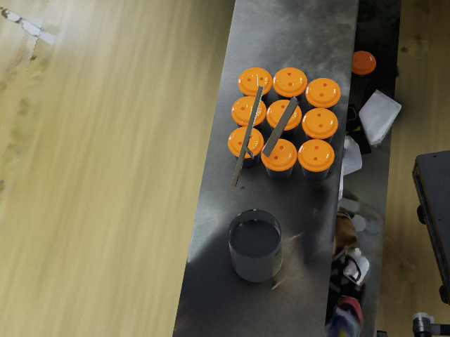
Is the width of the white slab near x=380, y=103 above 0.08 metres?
Yes.
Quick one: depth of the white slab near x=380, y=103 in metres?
2.64 metres.
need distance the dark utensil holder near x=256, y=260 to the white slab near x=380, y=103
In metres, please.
0.91 metres.
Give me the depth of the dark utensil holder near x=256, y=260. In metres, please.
1.94 metres.
